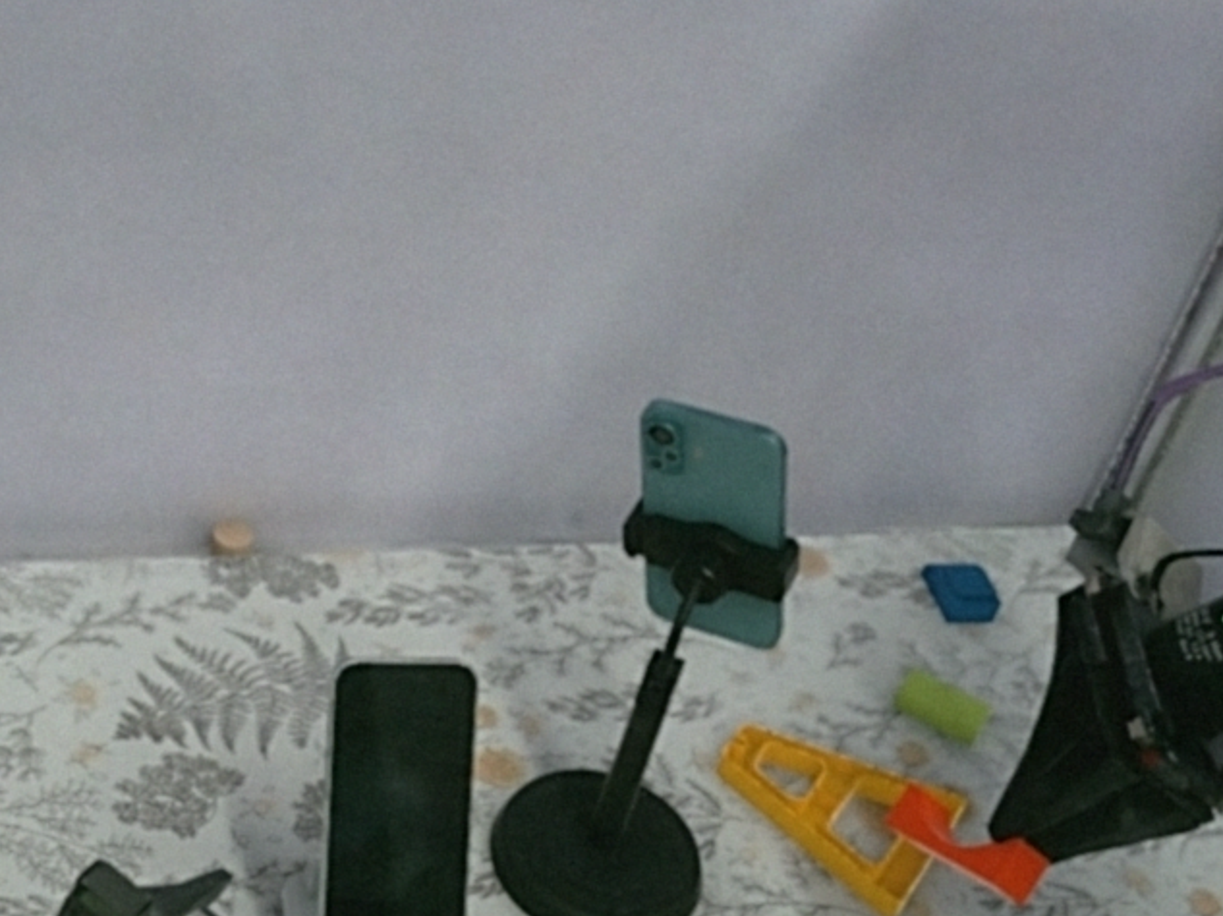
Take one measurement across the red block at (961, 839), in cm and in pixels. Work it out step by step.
Actual size ≈ 7.8 cm
Edges: (896, 803), (1037, 882)
Size in the image = √((1037 - 896)² + (882 - 803)²) = 162 px
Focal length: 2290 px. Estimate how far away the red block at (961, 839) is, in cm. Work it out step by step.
Distance = focal length × actual size / size in the image = 2290 × 7.8 / 162 = 110.3 cm
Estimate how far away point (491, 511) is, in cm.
141.7
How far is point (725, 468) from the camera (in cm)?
107.3
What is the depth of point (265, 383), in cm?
131.4
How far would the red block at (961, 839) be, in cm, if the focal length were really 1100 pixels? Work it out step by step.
Distance = focal length × actual size / size in the image = 1100 × 7.8 / 162 = 53.0 cm
